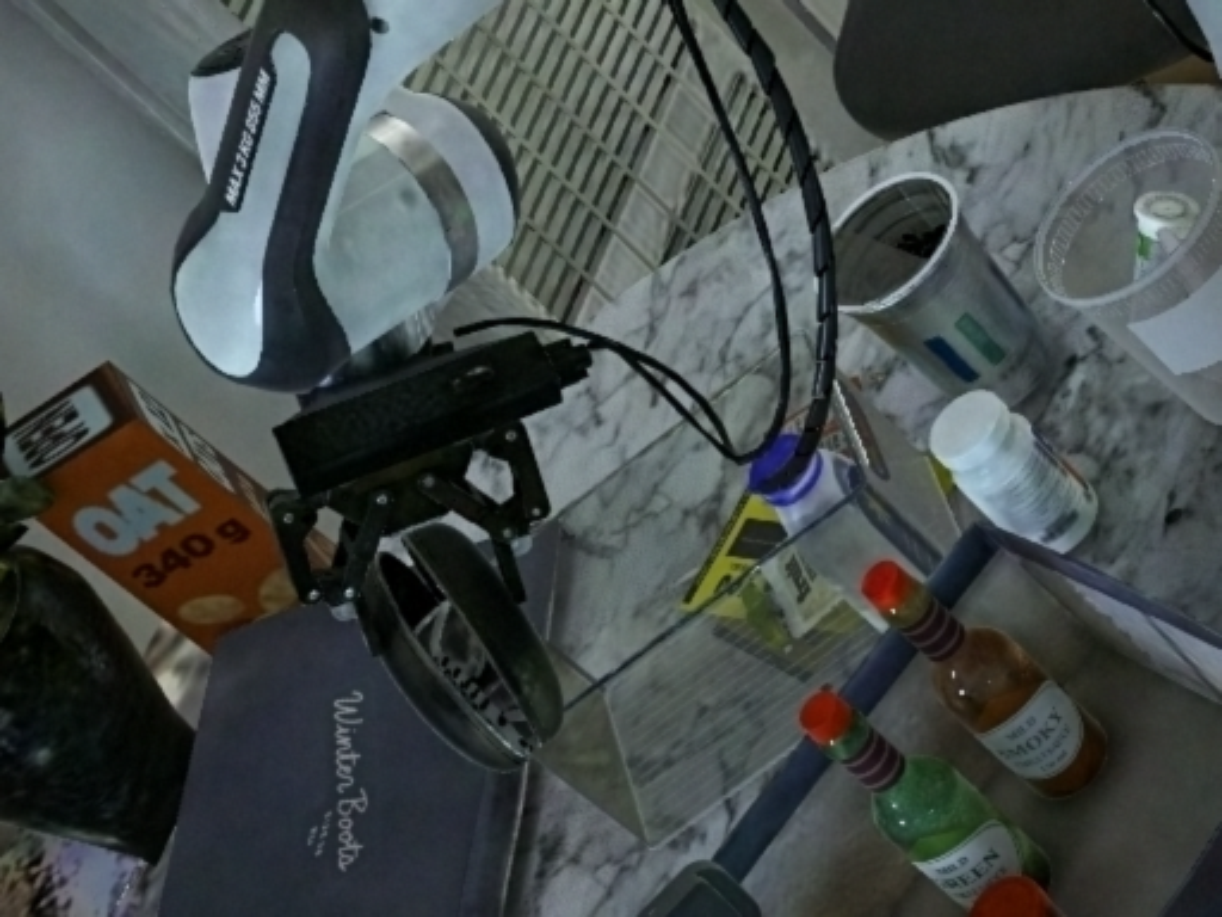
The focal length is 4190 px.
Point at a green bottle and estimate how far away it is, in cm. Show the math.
Position in the image: (900, 803)
Edges: (901, 852), (967, 781)
Apparent span = sqrt((967 - 901)^2 + (852 - 781)^2) = 97 px
Actual span ≈ 4.9 cm
Depth = focal length * actual span / apparent span = 4190 * 4.9 / 97 = 211.7 cm
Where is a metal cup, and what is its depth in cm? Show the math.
Position in the image: (989, 342)
Edges: (916, 367), (1011, 281)
Apparent span = sqrt((1011 - 916)^2 + (367 - 281)^2) = 128 px
Actual span ≈ 7.3 cm
Depth = focal length * actual span / apparent span = 4190 * 7.3 / 128 = 239.0 cm
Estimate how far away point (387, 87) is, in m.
1.880
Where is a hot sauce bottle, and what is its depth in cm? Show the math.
Position in the image: (1046, 715)
Edges: (959, 723), (1025, 653)
Apparent span = sqrt((1025 - 959)^2 + (723 - 653)^2) = 96 px
Actual span ≈ 4.9 cm
Depth = focal length * actual span / apparent span = 4190 * 4.9 / 96 = 213.9 cm
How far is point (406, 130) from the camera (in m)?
2.017
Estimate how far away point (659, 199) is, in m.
3.569
